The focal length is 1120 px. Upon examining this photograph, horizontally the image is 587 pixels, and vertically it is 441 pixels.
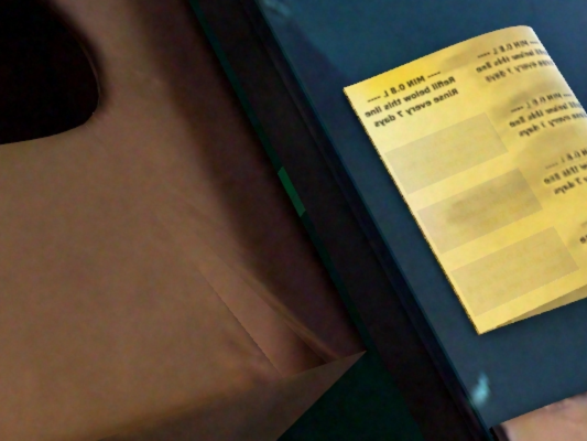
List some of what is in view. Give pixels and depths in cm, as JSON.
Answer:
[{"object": "yellow printed label", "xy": [456, 227], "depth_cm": 56.5}]

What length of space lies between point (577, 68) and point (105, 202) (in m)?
0.30

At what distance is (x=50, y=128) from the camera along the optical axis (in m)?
0.87

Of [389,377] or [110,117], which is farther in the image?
[389,377]

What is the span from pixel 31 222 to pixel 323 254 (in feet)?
3.05

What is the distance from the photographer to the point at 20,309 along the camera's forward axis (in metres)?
0.55

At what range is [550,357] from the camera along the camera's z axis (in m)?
0.56

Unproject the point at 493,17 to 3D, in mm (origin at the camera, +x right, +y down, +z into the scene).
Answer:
(122, -124, 683)

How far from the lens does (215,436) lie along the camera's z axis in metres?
0.64

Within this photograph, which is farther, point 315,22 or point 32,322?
point 315,22

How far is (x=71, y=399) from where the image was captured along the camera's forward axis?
0.54 m

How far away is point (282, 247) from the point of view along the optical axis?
0.63 metres

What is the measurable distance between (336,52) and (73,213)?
0.17m

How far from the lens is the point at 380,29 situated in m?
0.64

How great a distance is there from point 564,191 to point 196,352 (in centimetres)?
20.7

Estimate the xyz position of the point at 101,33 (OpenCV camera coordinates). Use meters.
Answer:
(-0.113, -0.110, 0.664)

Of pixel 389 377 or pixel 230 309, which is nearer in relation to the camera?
pixel 230 309

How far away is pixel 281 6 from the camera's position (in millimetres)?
615
